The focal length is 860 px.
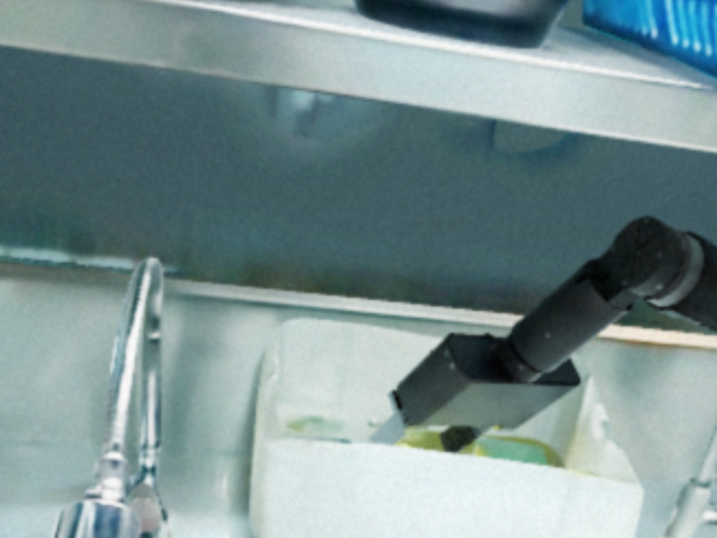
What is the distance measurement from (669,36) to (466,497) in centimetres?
37.3

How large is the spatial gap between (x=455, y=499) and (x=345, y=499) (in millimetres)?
88

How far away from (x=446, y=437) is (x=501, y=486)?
5.72 inches

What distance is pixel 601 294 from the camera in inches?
24.59

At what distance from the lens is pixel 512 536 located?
0.687 meters

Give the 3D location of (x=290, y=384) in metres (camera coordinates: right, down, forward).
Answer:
(-0.066, 0.112, 0.834)

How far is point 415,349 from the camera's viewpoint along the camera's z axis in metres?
0.829

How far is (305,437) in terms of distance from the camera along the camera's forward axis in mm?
682

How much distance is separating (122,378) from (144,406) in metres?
0.205

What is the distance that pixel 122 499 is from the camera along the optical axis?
0.474m

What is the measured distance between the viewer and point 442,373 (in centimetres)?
66.9

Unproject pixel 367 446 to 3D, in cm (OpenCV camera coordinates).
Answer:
(0.7, 14.2, 68.4)

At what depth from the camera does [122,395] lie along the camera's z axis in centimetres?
50.1

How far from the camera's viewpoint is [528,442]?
884mm

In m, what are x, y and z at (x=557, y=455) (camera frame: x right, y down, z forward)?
(0.202, 0.189, 0.863)

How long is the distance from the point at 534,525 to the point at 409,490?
4.20 inches

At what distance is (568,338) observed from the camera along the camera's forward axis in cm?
65.0
